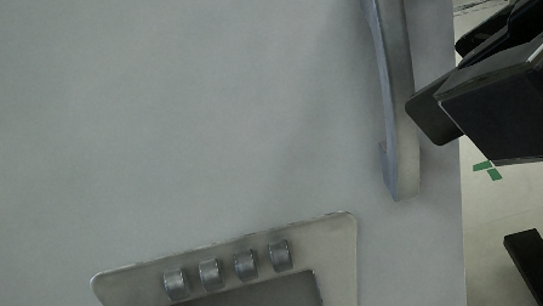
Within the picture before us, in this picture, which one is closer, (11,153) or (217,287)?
(11,153)

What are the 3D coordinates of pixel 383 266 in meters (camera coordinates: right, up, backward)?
(0.061, -0.062, -0.418)

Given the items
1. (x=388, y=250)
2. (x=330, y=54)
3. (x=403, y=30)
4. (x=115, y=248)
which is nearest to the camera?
(x=403, y=30)

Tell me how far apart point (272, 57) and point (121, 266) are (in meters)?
0.14

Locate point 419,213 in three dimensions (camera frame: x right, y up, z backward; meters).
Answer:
(0.077, -0.031, -0.396)

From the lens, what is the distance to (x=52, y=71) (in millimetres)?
311

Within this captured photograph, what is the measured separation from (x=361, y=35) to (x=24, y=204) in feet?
0.55

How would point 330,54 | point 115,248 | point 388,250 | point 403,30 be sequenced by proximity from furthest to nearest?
point 388,250, point 115,248, point 330,54, point 403,30

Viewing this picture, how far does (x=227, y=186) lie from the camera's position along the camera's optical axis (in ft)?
1.19

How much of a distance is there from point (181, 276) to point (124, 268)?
0.03 meters

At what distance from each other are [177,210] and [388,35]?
137 mm

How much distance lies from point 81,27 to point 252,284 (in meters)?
0.18

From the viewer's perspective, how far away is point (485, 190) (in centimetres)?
170.9

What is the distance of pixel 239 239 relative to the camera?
386 mm

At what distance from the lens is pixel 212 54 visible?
1.041 ft

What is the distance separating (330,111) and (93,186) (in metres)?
0.11

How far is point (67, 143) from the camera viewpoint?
1.098 feet

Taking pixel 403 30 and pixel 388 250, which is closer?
pixel 403 30

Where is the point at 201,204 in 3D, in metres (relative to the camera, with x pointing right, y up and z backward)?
(-0.033, -0.024, -0.369)

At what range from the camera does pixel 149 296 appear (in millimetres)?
402

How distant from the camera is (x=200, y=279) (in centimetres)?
40.0

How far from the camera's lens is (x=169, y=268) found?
0.39 m
